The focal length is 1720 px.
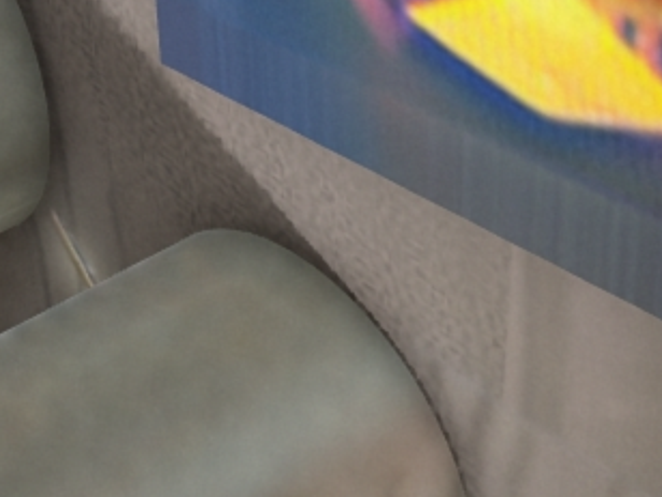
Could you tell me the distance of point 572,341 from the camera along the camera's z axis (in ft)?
0.578

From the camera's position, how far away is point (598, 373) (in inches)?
6.90

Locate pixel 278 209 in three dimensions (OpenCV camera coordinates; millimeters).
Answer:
(-6, -5, 206)

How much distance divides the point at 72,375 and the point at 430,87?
51 mm

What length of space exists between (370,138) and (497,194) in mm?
18

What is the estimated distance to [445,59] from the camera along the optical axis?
16.8cm

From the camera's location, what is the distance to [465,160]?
172mm

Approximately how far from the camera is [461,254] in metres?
0.184

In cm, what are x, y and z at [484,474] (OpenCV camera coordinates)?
(1.8, 2.6, 19.8)

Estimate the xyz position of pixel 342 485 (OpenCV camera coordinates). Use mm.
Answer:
(1, 26, 191)

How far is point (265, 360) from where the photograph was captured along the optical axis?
193 millimetres

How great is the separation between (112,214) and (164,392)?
5.5cm

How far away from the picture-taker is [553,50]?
0.514 ft

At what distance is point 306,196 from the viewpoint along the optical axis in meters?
0.201

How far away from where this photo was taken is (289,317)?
198 mm
